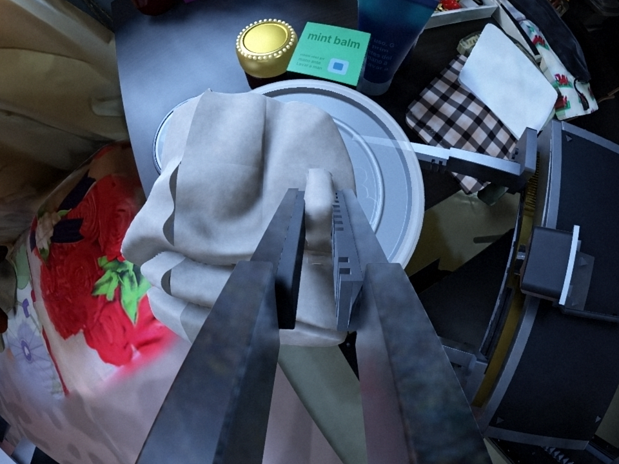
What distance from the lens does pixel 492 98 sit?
0.205 meters

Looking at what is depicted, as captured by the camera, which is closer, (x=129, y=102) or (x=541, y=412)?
(x=541, y=412)

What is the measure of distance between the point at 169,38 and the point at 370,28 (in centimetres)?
25.2

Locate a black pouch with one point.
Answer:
(560, 31)

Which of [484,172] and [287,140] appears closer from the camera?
[287,140]

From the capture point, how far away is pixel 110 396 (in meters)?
0.435

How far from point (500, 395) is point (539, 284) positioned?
0.058 meters

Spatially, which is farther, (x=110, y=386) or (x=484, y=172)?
(x=110, y=386)

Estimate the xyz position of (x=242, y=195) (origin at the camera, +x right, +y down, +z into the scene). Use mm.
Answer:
(-23, -12, 93)

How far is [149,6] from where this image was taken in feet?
0.749

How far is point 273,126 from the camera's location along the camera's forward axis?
104 mm

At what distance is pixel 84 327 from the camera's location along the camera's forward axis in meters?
0.451

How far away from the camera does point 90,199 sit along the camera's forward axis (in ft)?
1.531

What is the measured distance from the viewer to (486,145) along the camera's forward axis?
212 millimetres

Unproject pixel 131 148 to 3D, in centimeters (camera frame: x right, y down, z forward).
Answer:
(-41.5, -19.2, 53.4)

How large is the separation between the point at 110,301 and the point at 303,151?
560 millimetres

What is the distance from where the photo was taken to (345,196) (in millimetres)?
87

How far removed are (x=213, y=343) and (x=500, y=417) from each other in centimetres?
13.6
